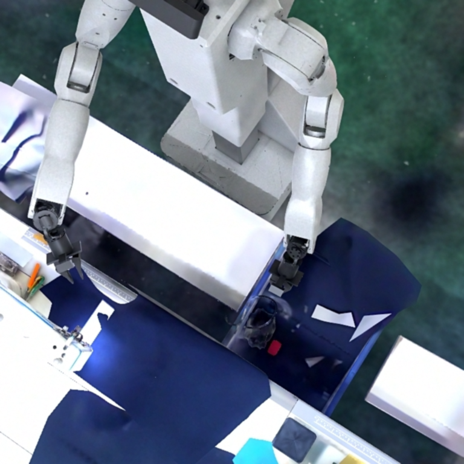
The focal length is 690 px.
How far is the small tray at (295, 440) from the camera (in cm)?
189.8
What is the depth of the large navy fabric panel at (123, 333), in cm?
204.9
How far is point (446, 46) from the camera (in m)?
2.887
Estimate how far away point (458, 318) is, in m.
2.690
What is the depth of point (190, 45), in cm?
146.7
